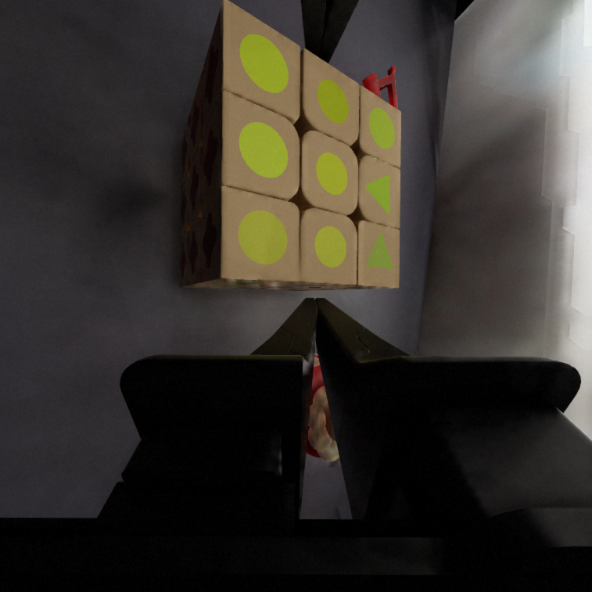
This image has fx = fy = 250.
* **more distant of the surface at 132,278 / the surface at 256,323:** The surface at 256,323
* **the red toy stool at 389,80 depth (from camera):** 20.0 centimeters
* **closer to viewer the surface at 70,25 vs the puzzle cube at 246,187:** The puzzle cube at 246,187
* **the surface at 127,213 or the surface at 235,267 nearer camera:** The surface at 235,267
